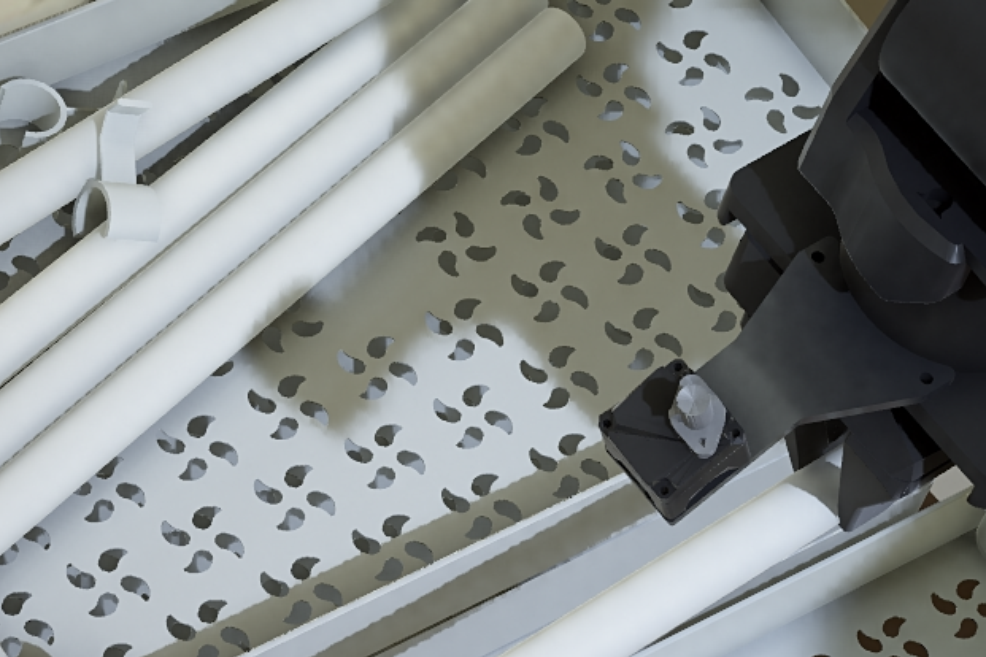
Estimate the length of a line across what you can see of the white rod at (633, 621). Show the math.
Physical size ≈ 1.7 cm
Opposite edges: (611, 585), (648, 644)
Size in pixels = sqrt((648 - 611)^2 + (644 - 585)^2) = 70 px
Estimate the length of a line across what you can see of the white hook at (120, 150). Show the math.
Physical size ≈ 3.8 cm
Opposite edges: (115, 237), (124, 98)
Size in pixels = sqrt((124 - 115)^2 + (237 - 98)^2) = 139 px
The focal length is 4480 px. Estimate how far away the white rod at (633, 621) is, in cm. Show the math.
Distance = focal length * physical size / size in pixels = 4480 * 1.7 / 70 = 108.8 cm
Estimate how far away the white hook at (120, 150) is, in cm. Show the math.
Distance = focal length * physical size / size in pixels = 4480 * 3.8 / 139 = 122.5 cm
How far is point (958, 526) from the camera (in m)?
1.370
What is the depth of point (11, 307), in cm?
120.0
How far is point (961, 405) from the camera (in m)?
1.057
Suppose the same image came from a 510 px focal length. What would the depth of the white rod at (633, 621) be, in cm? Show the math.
Distance = focal length * physical size / size in pixels = 510 * 1.7 / 70 = 12.4 cm
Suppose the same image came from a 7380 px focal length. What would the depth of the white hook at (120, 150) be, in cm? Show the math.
Distance = focal length * physical size / size in pixels = 7380 * 3.8 / 139 = 201.8 cm
